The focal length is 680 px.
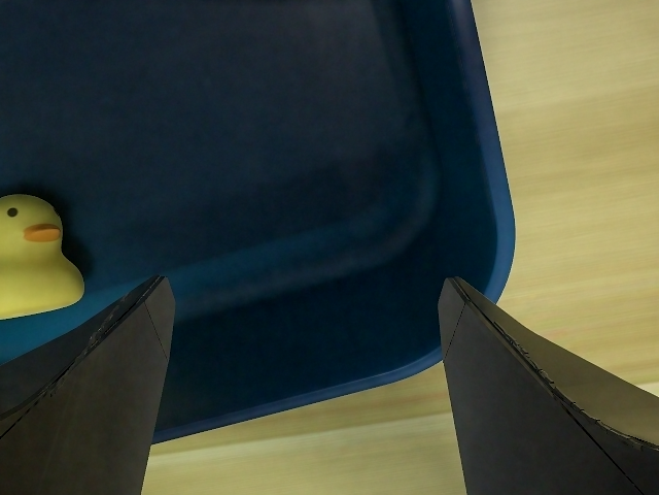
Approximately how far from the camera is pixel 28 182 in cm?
24.5

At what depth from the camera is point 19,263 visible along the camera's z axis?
225 mm

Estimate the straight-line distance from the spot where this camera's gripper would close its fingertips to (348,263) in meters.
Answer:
0.12

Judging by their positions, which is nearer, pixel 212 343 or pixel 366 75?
pixel 366 75

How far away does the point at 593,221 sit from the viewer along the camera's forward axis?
259mm

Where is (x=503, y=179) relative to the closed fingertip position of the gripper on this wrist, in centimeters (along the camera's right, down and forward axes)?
(5.2, -2.3, 4.0)

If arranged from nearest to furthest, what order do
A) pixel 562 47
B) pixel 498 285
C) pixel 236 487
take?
pixel 498 285
pixel 562 47
pixel 236 487

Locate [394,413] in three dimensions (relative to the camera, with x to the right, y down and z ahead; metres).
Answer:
(0.030, 0.075, 0.306)

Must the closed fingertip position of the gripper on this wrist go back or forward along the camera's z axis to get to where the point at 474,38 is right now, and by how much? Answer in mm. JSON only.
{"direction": "forward", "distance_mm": 21}

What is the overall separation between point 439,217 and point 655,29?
9.4 centimetres

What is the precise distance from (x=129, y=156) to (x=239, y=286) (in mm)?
65

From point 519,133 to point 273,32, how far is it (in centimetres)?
9.3

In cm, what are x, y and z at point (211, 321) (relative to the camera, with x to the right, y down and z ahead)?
(-4.6, 2.9, 26.4)

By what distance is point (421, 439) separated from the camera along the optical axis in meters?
0.32

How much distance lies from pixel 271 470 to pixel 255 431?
26mm

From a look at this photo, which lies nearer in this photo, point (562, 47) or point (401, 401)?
point (562, 47)

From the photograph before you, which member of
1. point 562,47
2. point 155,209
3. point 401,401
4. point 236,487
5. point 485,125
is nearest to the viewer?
point 485,125

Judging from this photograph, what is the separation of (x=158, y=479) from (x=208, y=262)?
12.7 cm

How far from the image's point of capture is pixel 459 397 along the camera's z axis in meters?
0.13

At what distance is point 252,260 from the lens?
263 mm

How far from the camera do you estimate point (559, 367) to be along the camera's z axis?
94mm

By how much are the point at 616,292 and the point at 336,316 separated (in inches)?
4.68

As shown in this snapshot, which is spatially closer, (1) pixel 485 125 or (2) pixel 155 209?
(1) pixel 485 125

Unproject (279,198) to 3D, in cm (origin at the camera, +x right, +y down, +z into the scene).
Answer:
(-1.8, -1.8, 25.0)

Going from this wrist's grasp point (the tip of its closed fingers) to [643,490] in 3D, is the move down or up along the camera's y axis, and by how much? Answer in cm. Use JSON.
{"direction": "down", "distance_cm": 1.8}

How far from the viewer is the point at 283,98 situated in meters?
0.23

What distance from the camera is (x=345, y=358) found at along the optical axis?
22.7 cm
